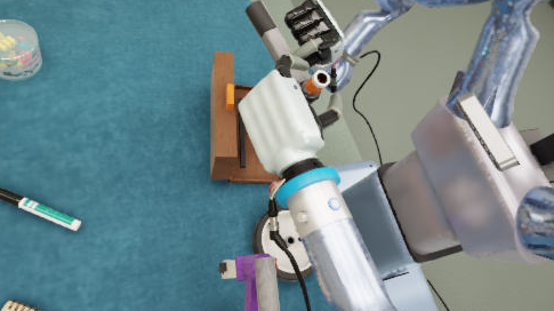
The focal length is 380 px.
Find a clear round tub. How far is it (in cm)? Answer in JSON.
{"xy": [18, 46], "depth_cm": 71.1}
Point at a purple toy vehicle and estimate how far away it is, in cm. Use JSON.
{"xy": [262, 298], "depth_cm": 41.6}
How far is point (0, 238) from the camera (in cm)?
61.4
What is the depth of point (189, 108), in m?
0.841
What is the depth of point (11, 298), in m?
0.580
